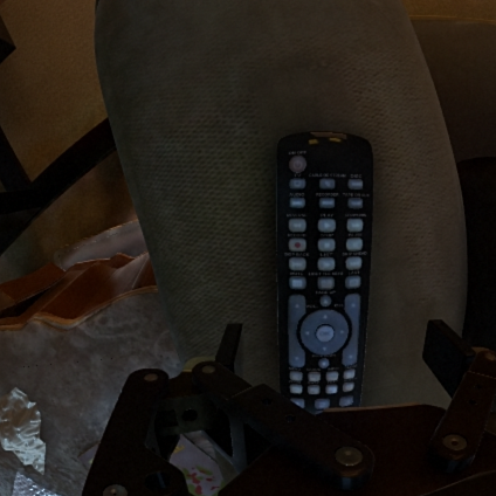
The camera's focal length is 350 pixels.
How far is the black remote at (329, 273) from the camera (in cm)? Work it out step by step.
Physical size ≈ 4.8 cm
Opposite edges: (277, 273), (370, 273)
Size in pixels = 370 − 277 = 93 px
Distance from the camera = focal length × physical size ÷ size in pixels = 350 × 4.8 ÷ 93 = 18.1 cm
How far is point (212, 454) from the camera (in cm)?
39.4
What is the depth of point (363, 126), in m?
0.188
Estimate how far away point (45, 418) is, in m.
0.337
